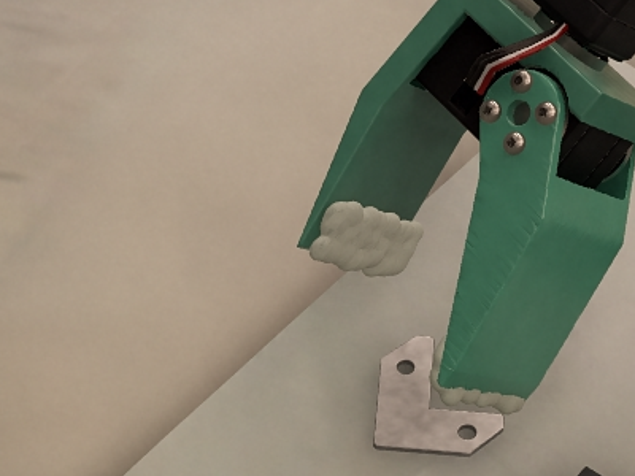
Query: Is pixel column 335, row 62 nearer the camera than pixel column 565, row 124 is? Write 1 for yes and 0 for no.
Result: 0
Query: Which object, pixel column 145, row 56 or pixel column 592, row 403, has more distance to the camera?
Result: Pixel column 145, row 56.
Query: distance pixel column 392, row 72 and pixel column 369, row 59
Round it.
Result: 0.14 meters.
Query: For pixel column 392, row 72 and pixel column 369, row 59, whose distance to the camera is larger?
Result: Pixel column 369, row 59.
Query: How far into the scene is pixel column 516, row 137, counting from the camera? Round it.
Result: 0.53 meters.
